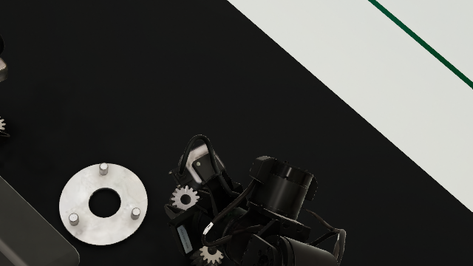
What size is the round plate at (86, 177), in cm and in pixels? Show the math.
True span: about 13.6 cm
Edge pixels: (72, 235), (134, 173)
Span in pixels = sqrt((134 - 72)^2 + (235 - 173)^2) = 88 px
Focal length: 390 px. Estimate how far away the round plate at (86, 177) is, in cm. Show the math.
Depth = focal length * true span / span in pixels = 390 * 13.6 / 88 = 60.3 cm
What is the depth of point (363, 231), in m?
0.776
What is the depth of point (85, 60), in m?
0.755
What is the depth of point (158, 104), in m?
0.761
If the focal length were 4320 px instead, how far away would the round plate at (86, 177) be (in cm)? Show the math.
Depth = focal length * true span / span in pixels = 4320 * 13.6 / 88 = 667.6 cm
